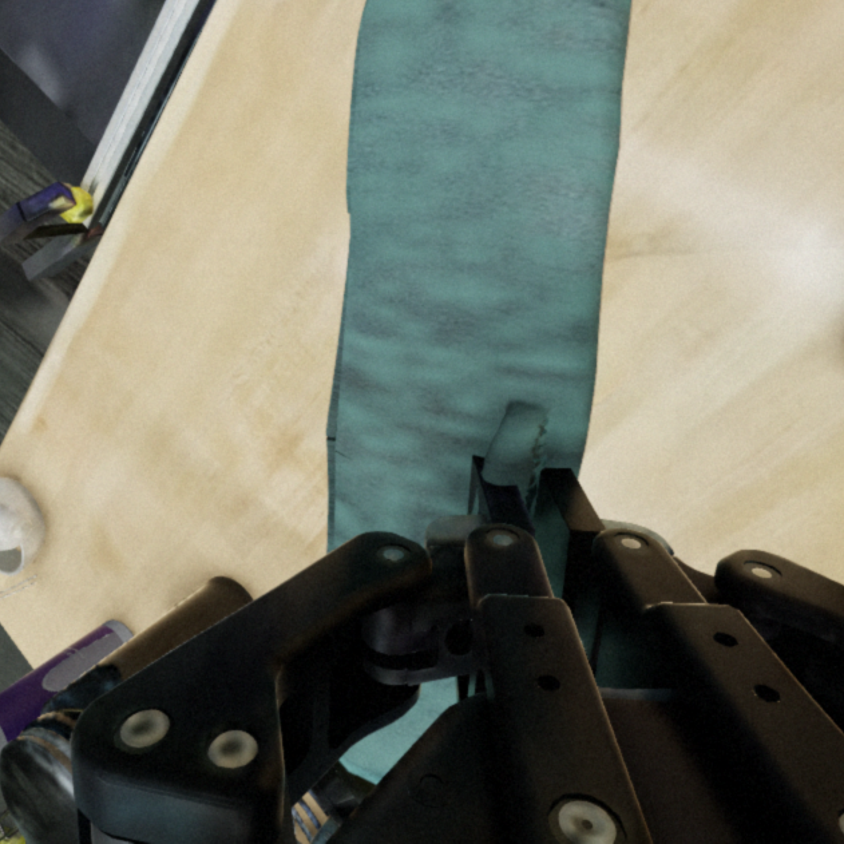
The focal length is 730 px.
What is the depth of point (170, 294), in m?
0.547
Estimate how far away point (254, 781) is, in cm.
7.2
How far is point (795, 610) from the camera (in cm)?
10.6
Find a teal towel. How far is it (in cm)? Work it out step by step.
Position in the image: (502, 278)
Edges: (349, 219), (606, 241)
Span in pixels = sqrt((606 - 349)**2 + (241 - 219)**2) = 258 px
Actual span ~ 5.7 cm
Distance from the camera = focal length * actual span / span in pixels = 730 * 5.7 / 258 = 16.1 cm
